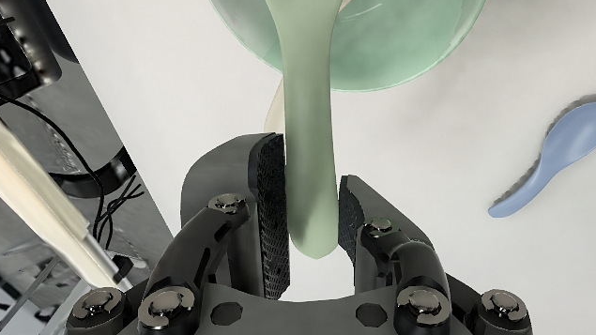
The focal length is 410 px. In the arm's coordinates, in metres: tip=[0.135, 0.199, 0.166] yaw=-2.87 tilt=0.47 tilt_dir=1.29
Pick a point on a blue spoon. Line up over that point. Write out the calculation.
Blue spoon: at (576, 141)
Going straight down, the gripper lands at: (385, 4)
Offset right in the image ≈ 0.155 m
Offset up in the image ≈ -0.095 m
Image right, in the arm's axes = (cos(yaw), sin(yaw)) = (cos(-2.87), sin(-2.87)) = (-0.963, -0.268)
Image up, in the arm's axes = (-sin(yaw), cos(yaw)) = (0.268, -0.963)
Move = offset right × image right + offset up × image up = 0.155 × (-0.963, -0.268) + (-0.095) × (0.268, -0.963) = (-0.175, 0.050) m
Target = tip + move = (0.135, 0.199) + (-0.175, 0.050) = (-0.040, 0.249) m
Length of the move = √((-0.175)² + 0.050²) = 0.182 m
Lined up already (within 0.02 m)? 0.182 ≥ 0.02, so no
